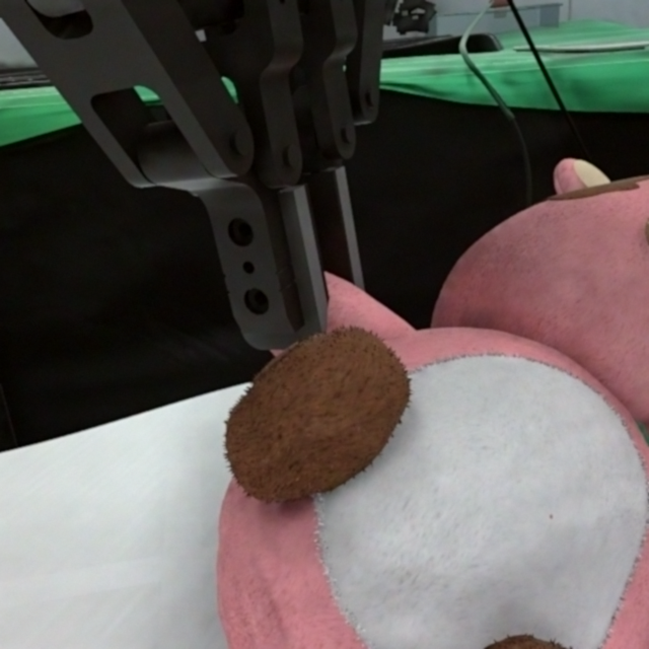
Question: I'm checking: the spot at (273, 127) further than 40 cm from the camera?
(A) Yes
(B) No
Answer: B

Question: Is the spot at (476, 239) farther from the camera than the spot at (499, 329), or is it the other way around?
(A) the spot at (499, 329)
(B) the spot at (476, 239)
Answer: B

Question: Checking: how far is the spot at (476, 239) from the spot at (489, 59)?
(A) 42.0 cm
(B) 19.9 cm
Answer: B

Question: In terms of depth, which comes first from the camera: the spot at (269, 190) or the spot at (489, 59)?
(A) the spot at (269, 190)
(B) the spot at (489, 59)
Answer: A

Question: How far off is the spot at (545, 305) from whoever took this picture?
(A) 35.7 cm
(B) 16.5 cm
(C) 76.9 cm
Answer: B

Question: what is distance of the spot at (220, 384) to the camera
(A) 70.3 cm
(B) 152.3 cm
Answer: A

